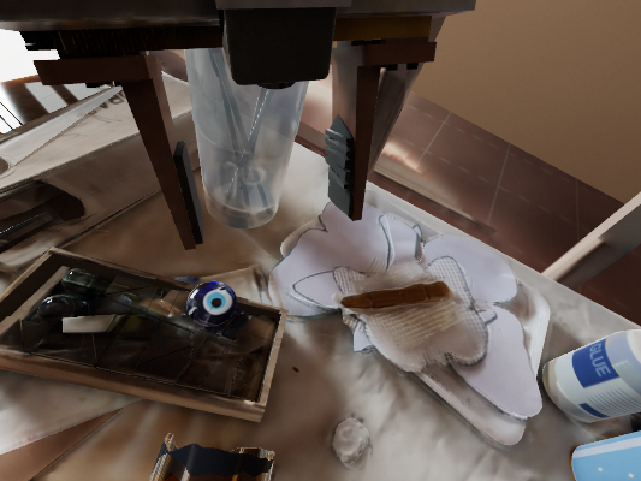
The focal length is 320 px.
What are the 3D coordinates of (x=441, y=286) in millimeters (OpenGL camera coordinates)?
(139, -53, -371)

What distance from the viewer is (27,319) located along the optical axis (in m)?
0.252

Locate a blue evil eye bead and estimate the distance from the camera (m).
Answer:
[221, 300], 0.270 m

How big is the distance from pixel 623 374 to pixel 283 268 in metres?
0.313

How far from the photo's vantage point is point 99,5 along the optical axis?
0.077 m

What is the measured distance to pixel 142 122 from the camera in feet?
0.324

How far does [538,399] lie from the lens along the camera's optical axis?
31.6 cm

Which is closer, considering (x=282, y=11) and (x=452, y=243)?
(x=282, y=11)

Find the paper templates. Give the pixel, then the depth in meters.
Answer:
(480, 321), 0.355 meters

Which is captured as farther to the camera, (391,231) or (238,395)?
(391,231)

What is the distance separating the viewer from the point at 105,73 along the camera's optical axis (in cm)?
8.6

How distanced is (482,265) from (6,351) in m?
0.479

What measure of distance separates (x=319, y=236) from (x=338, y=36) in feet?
0.943

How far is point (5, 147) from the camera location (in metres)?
0.304

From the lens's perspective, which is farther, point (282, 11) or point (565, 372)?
point (565, 372)

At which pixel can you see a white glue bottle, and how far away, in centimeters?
[629,376], 27.5 centimeters

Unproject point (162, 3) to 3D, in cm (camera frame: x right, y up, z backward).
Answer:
(-4.1, 6.1, -8.1)

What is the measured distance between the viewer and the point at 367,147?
12.7 cm

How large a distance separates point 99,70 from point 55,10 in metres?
0.014

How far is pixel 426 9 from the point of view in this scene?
0.102 meters
